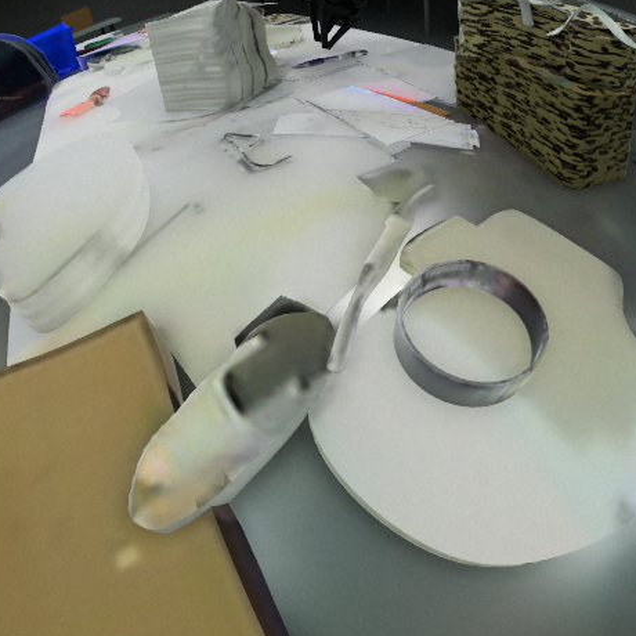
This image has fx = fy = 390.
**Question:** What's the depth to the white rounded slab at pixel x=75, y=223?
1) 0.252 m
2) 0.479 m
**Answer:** 1

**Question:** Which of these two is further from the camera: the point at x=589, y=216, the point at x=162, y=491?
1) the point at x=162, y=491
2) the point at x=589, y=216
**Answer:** 2

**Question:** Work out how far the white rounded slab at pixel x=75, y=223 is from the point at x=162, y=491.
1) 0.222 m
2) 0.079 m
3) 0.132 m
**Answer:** 1

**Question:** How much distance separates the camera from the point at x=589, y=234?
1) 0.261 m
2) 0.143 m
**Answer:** 1

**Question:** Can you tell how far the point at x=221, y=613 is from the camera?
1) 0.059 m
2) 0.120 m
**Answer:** 2

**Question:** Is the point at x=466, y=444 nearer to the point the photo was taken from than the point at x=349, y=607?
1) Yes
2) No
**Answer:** 2

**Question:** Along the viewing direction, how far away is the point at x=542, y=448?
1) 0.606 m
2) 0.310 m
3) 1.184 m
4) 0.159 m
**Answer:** 4

